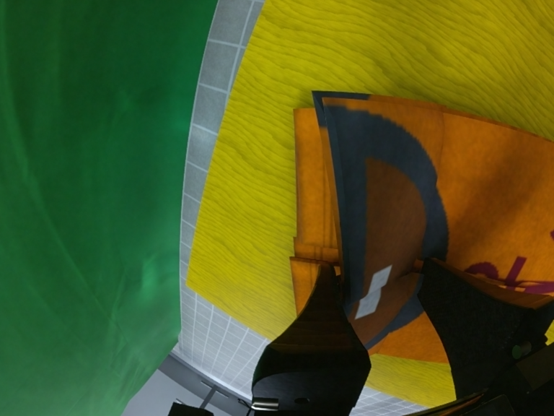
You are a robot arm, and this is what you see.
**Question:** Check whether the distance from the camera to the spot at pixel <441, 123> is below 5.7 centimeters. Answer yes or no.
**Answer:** No

